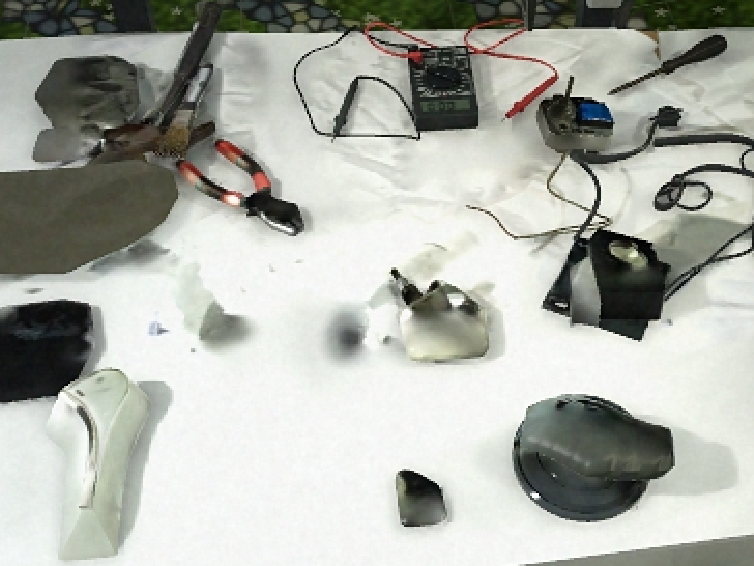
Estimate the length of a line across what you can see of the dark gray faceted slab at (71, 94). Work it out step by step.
True size ≈ 11.2 cm
Opposite edges: (35, 97), (138, 89)
Apparent size = √((138 - 35)² + (97 - 89)²) = 103 px
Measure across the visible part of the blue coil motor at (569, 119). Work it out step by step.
True size ≈ 8.6 cm
Opposite edges: (544, 99), (606, 149)
Apparent size = √((606 - 544)² + (149 - 99)²) = 80 px
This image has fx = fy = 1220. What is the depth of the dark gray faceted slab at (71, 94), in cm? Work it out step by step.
Depth = focal length · true size / apparent size = 1220 · 11.2 / 103 = 132.7 cm
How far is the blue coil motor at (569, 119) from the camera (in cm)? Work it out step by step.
Depth = focal length · true size / apparent size = 1220 · 8.6 / 80 = 131.2 cm
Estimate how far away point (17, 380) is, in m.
1.087
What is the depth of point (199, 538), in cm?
99.3
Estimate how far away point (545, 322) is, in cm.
115.2
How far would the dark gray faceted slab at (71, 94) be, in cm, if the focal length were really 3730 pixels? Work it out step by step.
Depth = focal length · true size / apparent size = 3730 · 11.2 / 103 = 405.6 cm
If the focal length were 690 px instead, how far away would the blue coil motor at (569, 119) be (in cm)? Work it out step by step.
Depth = focal length · true size / apparent size = 690 · 8.6 / 80 = 74.2 cm
